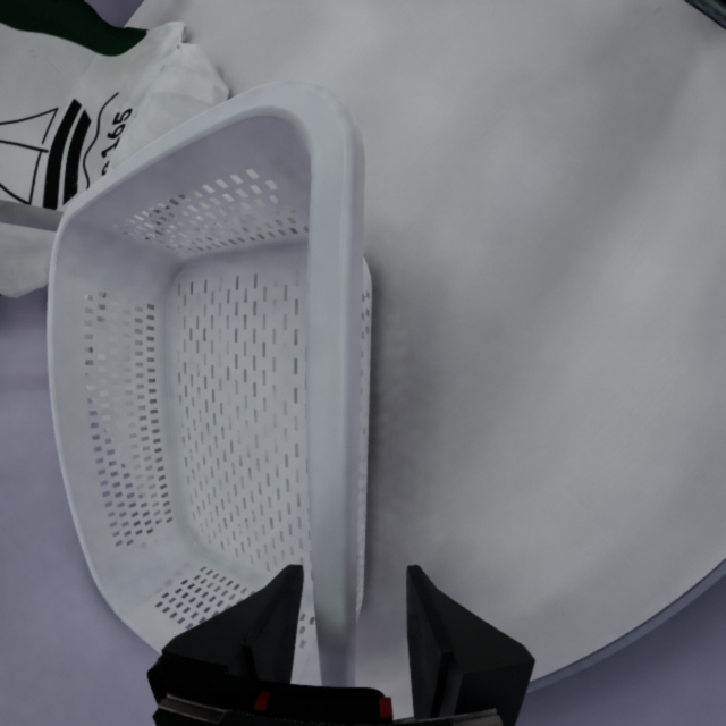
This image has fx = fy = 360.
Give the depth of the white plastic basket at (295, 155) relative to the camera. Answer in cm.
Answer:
12.5
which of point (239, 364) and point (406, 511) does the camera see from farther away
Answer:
point (239, 364)
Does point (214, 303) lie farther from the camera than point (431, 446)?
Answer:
yes
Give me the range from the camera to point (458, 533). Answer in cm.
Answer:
19.5
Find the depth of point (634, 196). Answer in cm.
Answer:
13.9
